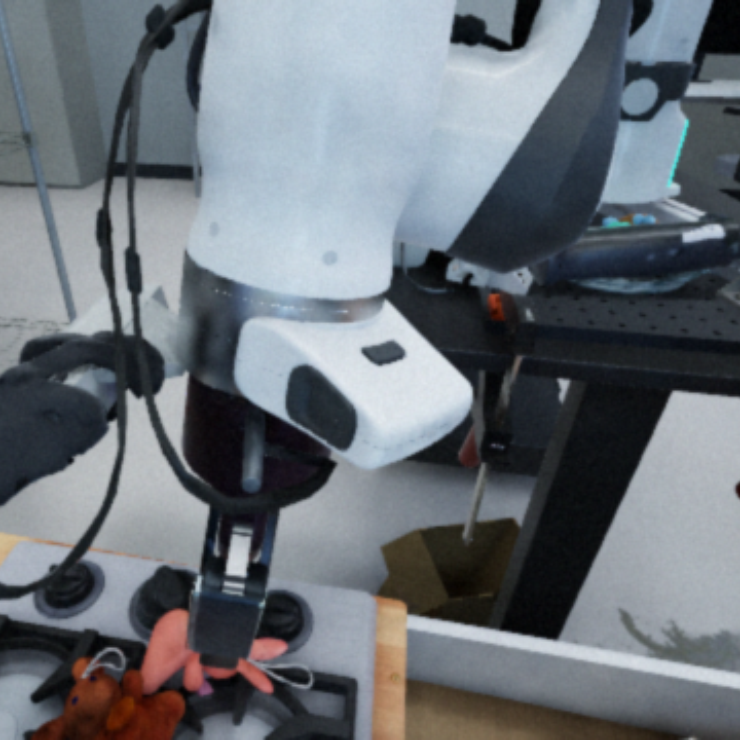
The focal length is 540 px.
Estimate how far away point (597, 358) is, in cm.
44.6
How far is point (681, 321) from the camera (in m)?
0.477
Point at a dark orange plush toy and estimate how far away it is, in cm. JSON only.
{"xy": [97, 708], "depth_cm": 28.0}
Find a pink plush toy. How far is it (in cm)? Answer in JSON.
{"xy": [157, 667], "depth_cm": 31.8}
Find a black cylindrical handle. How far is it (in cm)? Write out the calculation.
Location: (662, 245)
Opposite edges: (679, 222), (686, 281)
Size in the image = √((686 − 679)² + (281 − 222)²) = 59 px
Actual size ≈ 5.8 cm
Distance = focal length × actual size ÷ size in the image = 540 × 5.8 ÷ 59 = 53.1 cm
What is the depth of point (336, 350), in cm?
19.4
